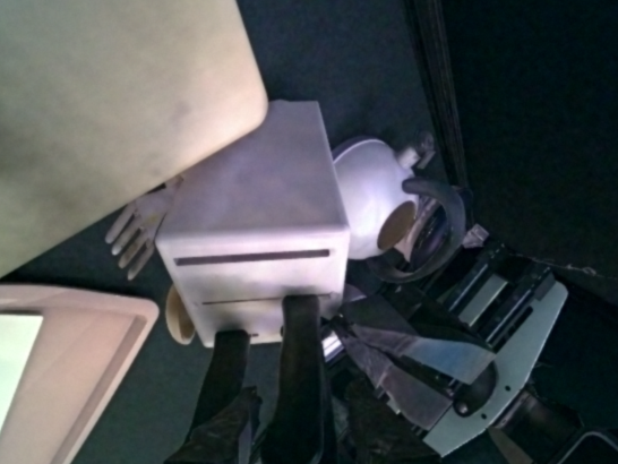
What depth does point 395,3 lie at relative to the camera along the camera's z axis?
0.221 meters

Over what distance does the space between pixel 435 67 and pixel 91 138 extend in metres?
0.288

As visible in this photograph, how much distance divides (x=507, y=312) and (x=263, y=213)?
0.142 metres

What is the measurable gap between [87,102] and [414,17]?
0.870 feet

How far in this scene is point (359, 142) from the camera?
0.857 ft

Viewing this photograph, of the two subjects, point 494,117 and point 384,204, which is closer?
point 384,204

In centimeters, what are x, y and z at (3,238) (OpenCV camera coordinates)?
(-6.4, 0.1, 6.2)

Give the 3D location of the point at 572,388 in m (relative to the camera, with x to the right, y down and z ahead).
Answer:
(0.445, 0.264, 0.481)

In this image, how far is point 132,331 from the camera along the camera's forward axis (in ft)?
0.743

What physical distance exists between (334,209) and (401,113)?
0.786ft

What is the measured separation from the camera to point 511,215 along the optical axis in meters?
0.467

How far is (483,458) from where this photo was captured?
1.847 feet

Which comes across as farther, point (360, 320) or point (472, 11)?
point (472, 11)

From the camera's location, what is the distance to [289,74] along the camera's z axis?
199 mm

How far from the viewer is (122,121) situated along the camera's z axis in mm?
64

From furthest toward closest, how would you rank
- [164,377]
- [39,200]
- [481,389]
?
[164,377], [481,389], [39,200]

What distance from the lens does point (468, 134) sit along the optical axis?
36.3 cm
